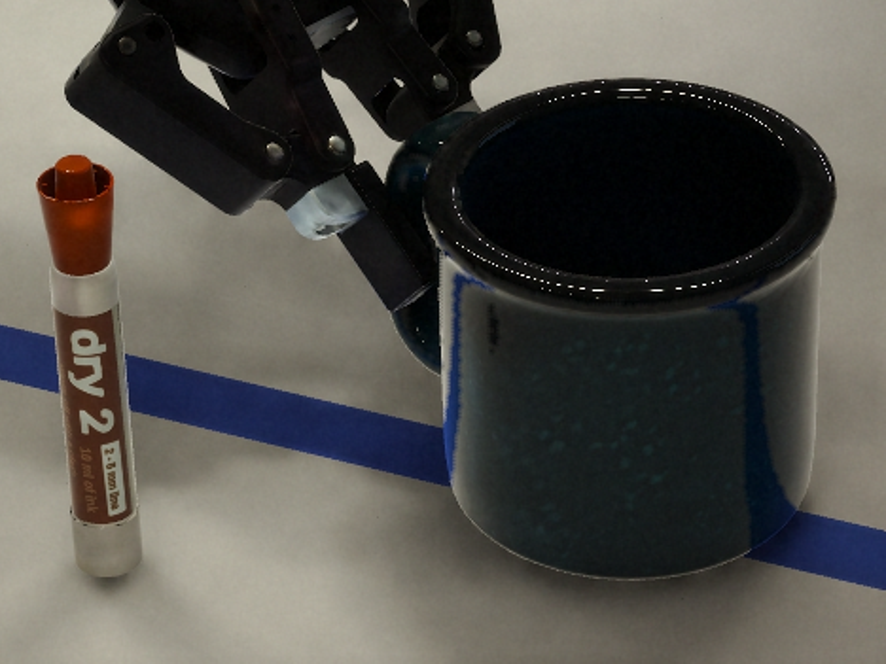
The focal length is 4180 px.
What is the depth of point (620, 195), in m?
1.10
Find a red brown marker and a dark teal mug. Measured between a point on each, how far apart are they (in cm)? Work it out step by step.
Red brown marker: at (106, 494), depth: about 106.2 cm
Dark teal mug: at (584, 451), depth: about 103.9 cm
Difference in the image plane: about 12.0 cm
Depth difference = 106.2 - 103.9 = 2.3 cm
Distance = sqrt(difference in the image plane^2 + depth difference^2) = sqrt(12.0^2 + 2.3^2) = 12.2 cm
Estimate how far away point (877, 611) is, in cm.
105.1
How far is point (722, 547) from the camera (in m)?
1.06
